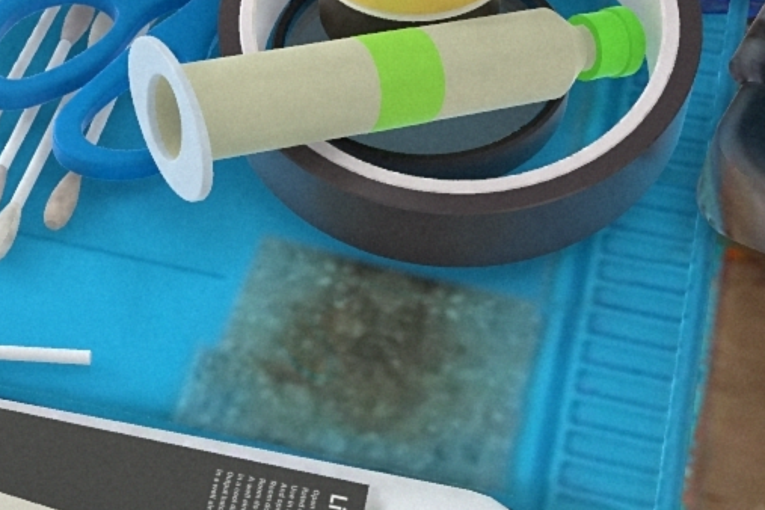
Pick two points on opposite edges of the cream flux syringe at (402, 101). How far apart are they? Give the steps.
True size ≈ 8.4 cm
Opposite edges: (139, 121), (568, 90)
Apparent size = sqrt((568 - 139)^2 + (121 - 90)^2) = 430 px
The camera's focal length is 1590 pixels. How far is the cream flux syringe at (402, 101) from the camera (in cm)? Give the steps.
Distance = focal length * true size / apparent size = 1590 * 8.4 / 430 = 31.1 cm
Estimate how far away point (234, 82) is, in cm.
27.9
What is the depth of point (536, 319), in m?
0.294
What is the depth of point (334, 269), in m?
0.305
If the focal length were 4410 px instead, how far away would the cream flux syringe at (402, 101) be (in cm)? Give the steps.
Distance = focal length * true size / apparent size = 4410 * 8.4 / 430 = 86.1 cm
